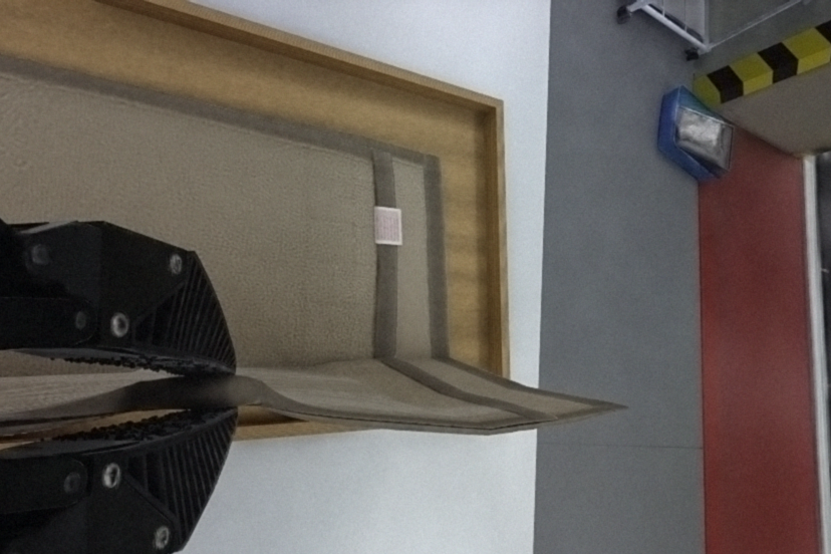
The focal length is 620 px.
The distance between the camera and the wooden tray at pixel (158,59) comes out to 0.370 m.
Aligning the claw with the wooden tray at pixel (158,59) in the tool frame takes 0.120 m to the left and 0.194 m up.
